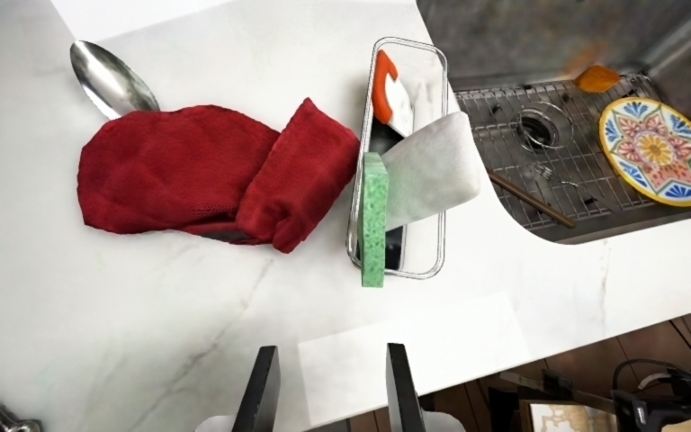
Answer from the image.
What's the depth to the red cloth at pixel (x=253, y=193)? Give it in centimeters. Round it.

The camera is 23 centimeters from the red cloth at pixel (x=253, y=193).

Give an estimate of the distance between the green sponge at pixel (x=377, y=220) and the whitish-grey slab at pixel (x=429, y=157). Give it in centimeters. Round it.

The distance is about 8 centimeters.

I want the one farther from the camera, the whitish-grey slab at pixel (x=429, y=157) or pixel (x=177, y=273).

That would be pixel (x=177, y=273).

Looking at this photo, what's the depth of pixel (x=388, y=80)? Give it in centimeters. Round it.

Around 29 centimeters.

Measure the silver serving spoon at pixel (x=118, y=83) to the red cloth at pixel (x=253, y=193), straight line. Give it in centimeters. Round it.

Straight line: 19 centimeters.

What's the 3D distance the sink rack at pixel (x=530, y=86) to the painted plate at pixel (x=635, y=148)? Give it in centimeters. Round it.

approx 25 centimeters

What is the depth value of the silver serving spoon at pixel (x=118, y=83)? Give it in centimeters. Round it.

Approximately 29 centimeters.

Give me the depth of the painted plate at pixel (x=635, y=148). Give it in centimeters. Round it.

The painted plate at pixel (x=635, y=148) sits about 64 centimeters away.

